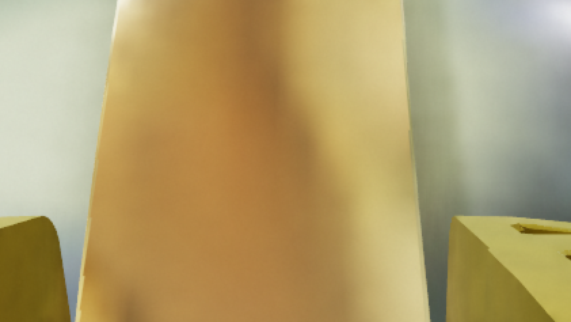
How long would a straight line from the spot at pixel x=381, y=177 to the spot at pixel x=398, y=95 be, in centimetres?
0.9 centimetres.

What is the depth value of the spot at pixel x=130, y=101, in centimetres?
7.7 centimetres.

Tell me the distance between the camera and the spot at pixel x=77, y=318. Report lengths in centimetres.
6.7 centimetres.

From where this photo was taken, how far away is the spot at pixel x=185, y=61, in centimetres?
7.9 centimetres.

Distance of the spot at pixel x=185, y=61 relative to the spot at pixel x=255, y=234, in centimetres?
2.1 centimetres.

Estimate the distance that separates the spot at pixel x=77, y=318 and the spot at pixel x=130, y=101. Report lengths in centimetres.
2.2 centimetres.

